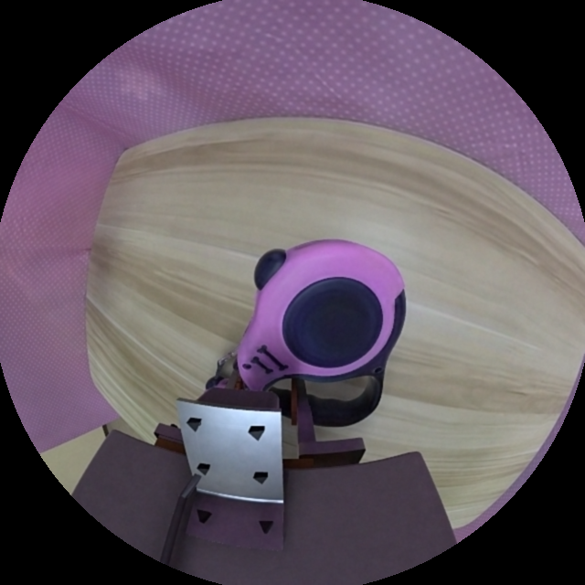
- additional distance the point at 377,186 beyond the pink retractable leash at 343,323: 7.7 cm.
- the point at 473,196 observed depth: 14.2 cm.
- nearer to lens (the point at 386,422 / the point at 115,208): The point at 386,422.
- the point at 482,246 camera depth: 14.3 cm.
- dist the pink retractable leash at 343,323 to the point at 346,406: 8.3 cm.
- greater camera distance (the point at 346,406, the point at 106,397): The point at 106,397.
